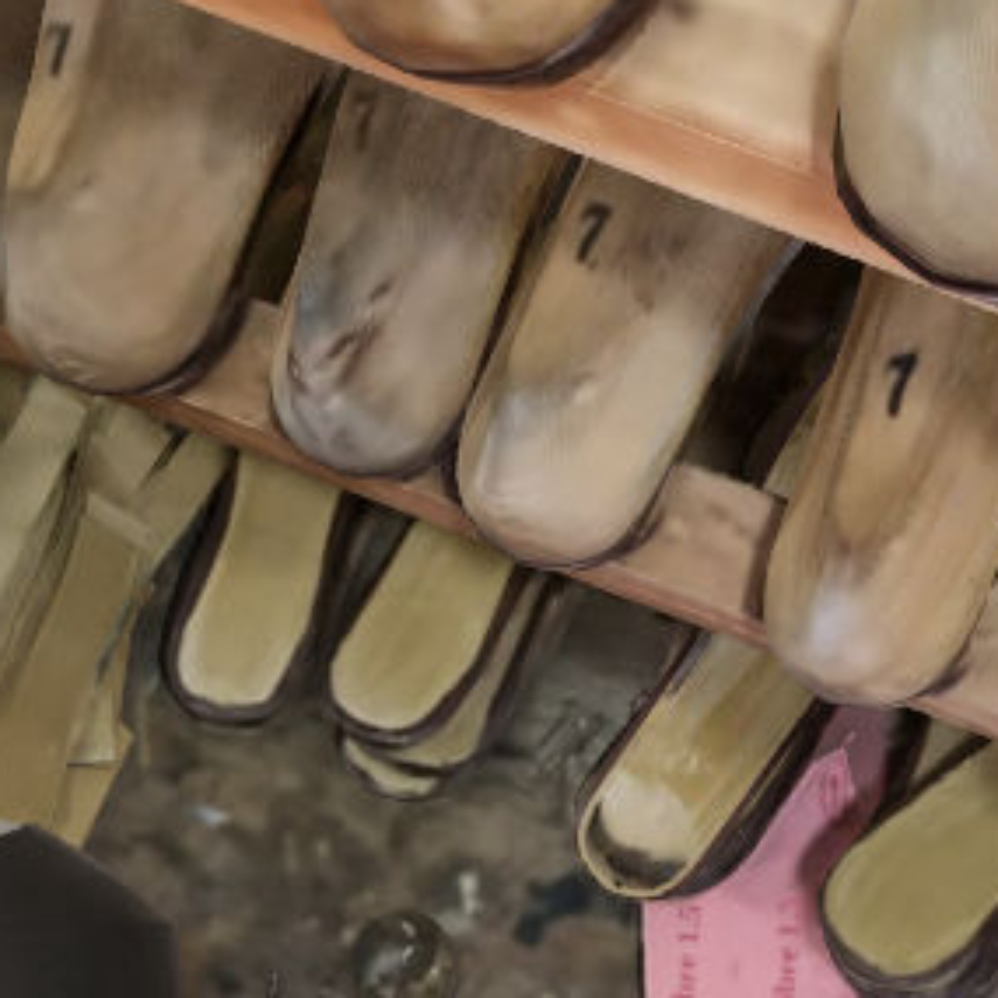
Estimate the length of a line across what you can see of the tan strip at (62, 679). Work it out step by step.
Real size ≈ 3.2 cm
Edges: (18, 663), (97, 692)
Size in the image = √((97 − 18)² + (692 − 663)²) = 84 px
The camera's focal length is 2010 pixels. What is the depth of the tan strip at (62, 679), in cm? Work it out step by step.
Distance from the camera = focal length × real size ÷ size in the image = 2010 × 3.2 ÷ 84 = 76.6 cm
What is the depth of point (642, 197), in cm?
49.5
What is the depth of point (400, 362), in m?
0.516
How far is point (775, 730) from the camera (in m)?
0.733
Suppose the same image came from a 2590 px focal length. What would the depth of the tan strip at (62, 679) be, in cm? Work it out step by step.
Distance from the camera = focal length × real size ÷ size in the image = 2590 × 3.2 ÷ 84 = 98.7 cm
